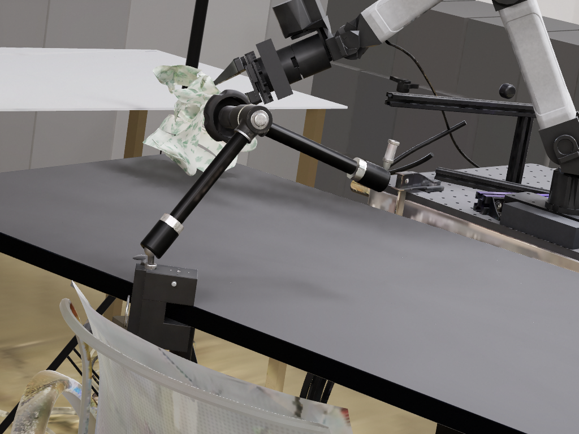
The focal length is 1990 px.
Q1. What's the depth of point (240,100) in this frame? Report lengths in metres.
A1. 2.63

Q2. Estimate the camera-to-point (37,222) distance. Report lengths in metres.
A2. 2.77

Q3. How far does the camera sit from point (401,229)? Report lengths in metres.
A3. 3.04

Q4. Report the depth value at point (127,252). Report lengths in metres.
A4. 2.69

